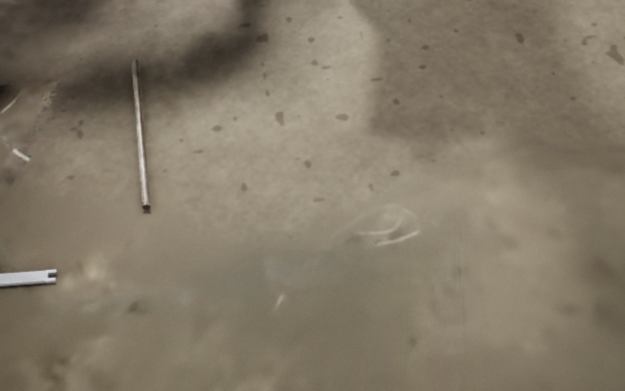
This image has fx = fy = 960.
(1) Length of the straight line joining the long rod at x=141, y=142 and the flat wrench at x=39, y=277 (m)? Just the number.
Solution: 0.167
(2) Does the surface at x=12, y=273 sit beyond the 2 meters mark from the camera?
Solution: Nope.
(3) How much is the distance from the surface at x=145, y=175 to the surface at x=134, y=73 (m)? Just the number.
Solution: 0.138
(4) Can you tell how far the long rod at x=141, y=142 is from the camera (m)? Just the number.
Solution: 0.932
(5) distance camera the flat wrench at x=39, y=277
I need it in m. Just the number.
Solution: 0.846
(6) What's the depth of the surface at x=139, y=118 in this frame (m)? Just the number.
Solution: 0.951
(7) Let me know the depth of the surface at x=134, y=73. I need it in m. Just the number.
Solution: 0.990
